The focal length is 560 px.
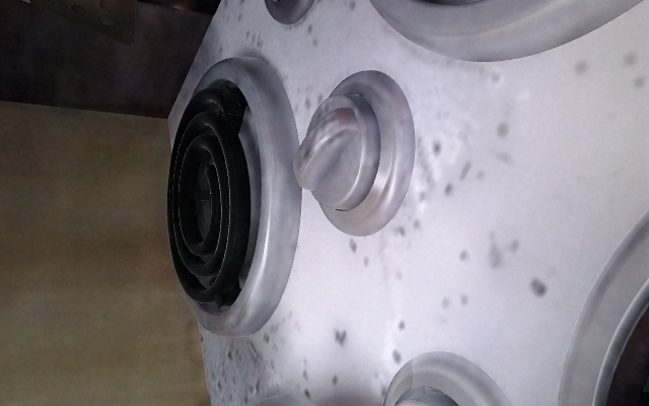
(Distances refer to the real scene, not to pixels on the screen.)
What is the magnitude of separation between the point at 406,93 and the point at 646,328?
9.9 centimetres

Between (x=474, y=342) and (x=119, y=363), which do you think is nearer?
(x=474, y=342)

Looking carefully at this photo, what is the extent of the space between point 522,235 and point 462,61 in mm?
50

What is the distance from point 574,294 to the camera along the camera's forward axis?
11.9 centimetres

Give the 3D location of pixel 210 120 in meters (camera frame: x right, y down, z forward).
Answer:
(-0.052, -0.038, 0.254)

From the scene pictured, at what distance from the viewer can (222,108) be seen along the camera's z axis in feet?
0.80

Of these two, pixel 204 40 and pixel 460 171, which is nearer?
pixel 460 171

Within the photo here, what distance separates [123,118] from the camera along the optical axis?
1.189 feet

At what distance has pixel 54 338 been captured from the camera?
277 millimetres

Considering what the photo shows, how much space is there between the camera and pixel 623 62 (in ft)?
0.36

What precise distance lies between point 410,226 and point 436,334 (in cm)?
3.2

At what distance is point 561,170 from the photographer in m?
0.12

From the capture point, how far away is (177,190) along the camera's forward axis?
298mm

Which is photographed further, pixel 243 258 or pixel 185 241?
pixel 185 241

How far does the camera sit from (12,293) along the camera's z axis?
279mm

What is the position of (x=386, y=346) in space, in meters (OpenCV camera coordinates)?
(0.019, 0.044, 0.172)

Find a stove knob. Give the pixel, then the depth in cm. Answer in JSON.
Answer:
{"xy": [346, 159], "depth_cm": 17.2}

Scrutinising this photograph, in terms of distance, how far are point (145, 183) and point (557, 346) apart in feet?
0.93
